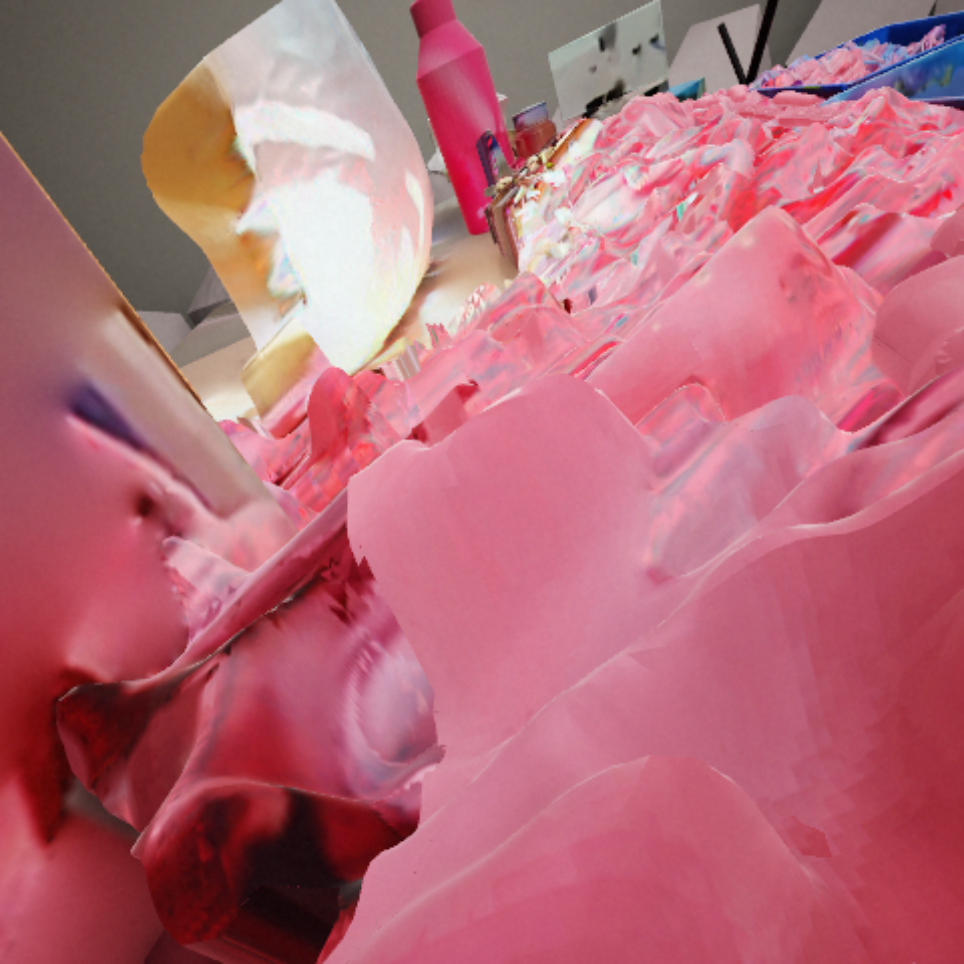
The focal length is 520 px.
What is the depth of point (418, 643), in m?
0.15
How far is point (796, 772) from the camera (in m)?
0.11
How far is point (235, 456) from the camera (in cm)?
20.6
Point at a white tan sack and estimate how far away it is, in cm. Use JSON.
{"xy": [328, 147], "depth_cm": 58.5}
